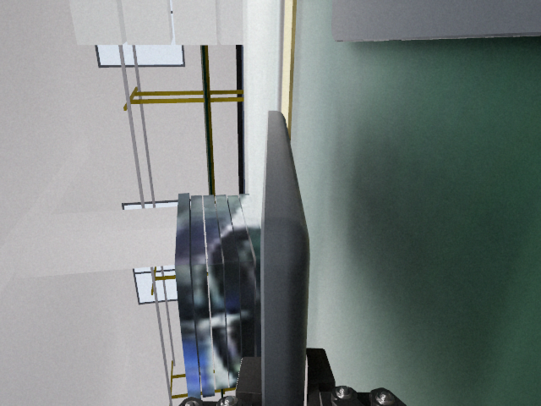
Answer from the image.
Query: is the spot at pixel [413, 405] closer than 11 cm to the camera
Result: No.
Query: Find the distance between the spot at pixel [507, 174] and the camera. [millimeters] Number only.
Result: 136
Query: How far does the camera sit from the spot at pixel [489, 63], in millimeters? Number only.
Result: 142
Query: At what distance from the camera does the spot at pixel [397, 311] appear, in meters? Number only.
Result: 0.223
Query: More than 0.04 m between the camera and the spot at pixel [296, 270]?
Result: Yes.
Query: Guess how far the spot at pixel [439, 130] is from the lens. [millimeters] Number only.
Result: 173
